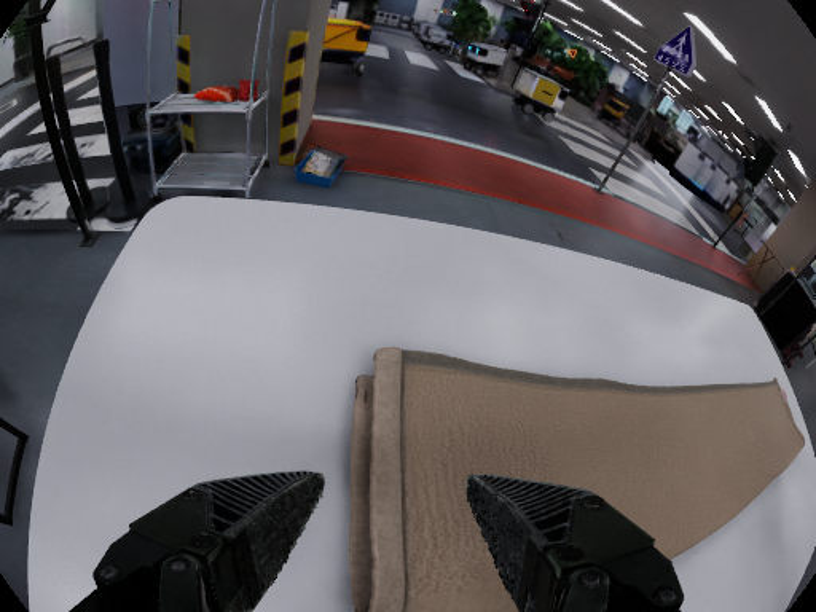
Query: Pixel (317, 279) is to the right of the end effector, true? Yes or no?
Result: no
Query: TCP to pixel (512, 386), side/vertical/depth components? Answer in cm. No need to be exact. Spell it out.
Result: right by eight centimetres, then up by three centimetres, then forward by nine centimetres
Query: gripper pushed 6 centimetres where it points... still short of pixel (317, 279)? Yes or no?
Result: yes
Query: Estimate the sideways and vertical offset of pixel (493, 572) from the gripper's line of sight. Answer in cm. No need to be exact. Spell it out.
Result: right by five centimetres, then down by seven centimetres
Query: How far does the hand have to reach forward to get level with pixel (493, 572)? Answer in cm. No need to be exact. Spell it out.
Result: two centimetres
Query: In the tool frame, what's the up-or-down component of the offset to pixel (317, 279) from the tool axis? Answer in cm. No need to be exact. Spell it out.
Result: up by eleven centimetres
